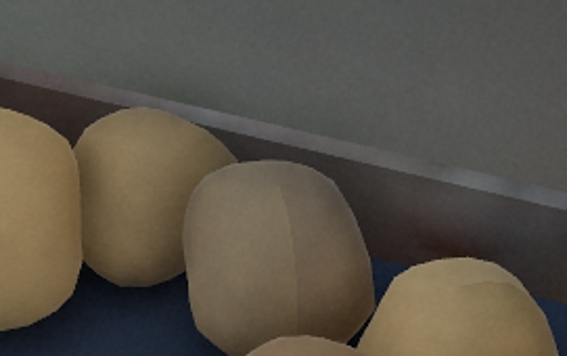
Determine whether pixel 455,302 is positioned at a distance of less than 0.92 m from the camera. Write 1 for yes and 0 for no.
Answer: 1
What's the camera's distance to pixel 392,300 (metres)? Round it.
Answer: 0.57
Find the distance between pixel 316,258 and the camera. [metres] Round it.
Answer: 0.58
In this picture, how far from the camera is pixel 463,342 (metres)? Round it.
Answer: 0.57
